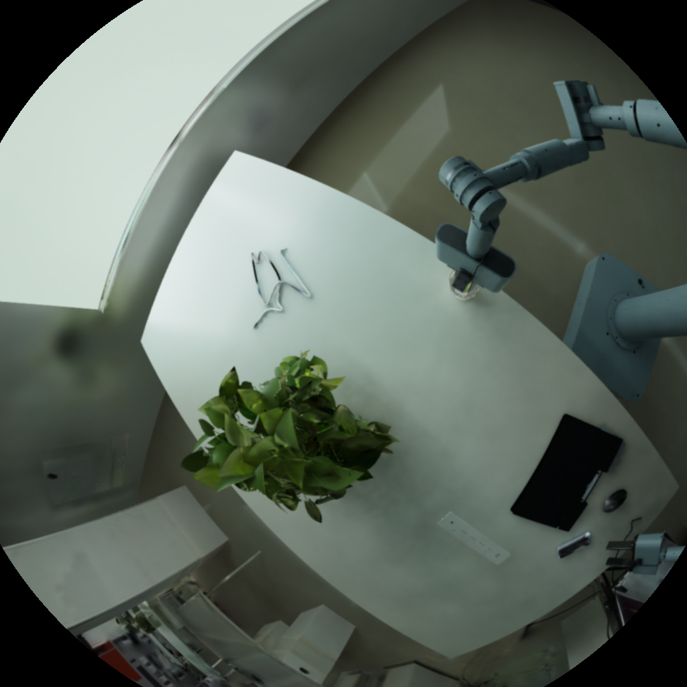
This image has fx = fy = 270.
| the black folder at x=563, y=497 distance from lens | 21 in |
| the white power strip at x=495, y=553 distance from lens | 23 in |
| the green potted plant at x=322, y=456 observed depth | 22 in |
| viewer distance to the point at x=510, y=471 | 24 in |
